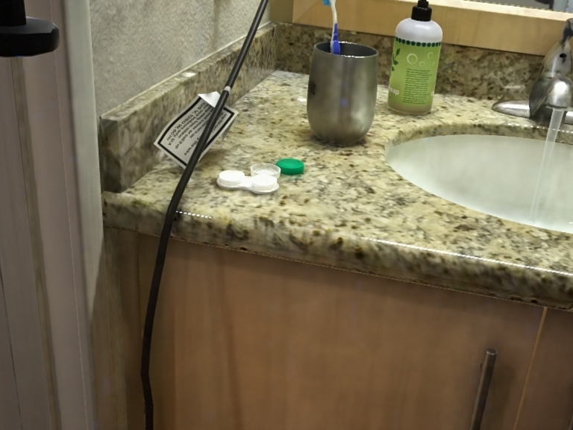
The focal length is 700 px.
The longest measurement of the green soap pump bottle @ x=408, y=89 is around 0.128 m.
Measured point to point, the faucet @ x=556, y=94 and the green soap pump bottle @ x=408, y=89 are 0.201 m apart.
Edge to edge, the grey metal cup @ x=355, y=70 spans 0.084 m.
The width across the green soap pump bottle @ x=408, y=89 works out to 0.064 m.
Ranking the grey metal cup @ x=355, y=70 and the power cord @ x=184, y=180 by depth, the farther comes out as the grey metal cup.
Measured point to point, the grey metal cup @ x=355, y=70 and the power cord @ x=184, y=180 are 0.263 m apart.
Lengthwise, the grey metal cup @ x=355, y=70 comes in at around 0.132 m.
